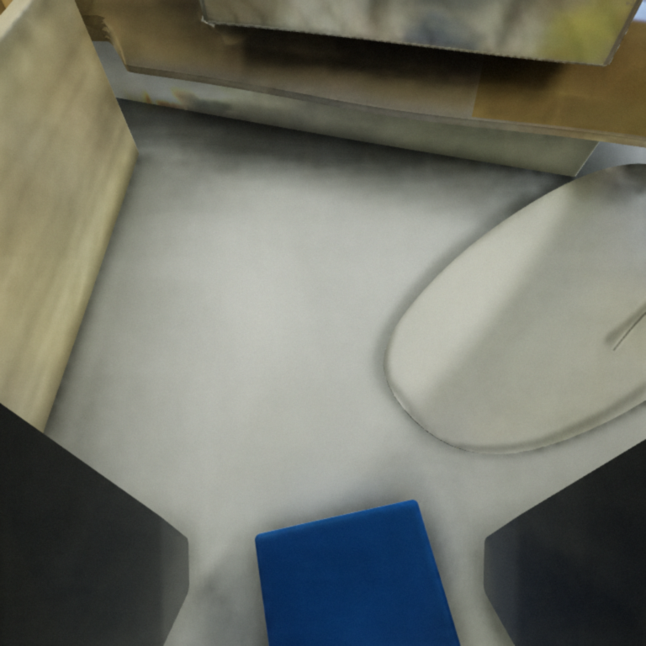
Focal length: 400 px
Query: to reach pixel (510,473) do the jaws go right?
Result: Yes
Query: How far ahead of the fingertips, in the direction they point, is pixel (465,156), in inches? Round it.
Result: Approx. 3 in
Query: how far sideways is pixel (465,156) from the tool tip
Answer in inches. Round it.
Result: Right by 2 in
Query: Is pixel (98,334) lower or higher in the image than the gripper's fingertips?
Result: Higher
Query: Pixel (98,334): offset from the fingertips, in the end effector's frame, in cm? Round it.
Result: Left by 7 cm, up by 5 cm, forward by 4 cm
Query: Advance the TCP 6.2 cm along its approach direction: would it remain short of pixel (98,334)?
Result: No
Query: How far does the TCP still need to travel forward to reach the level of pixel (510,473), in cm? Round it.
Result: Approx. 2 cm
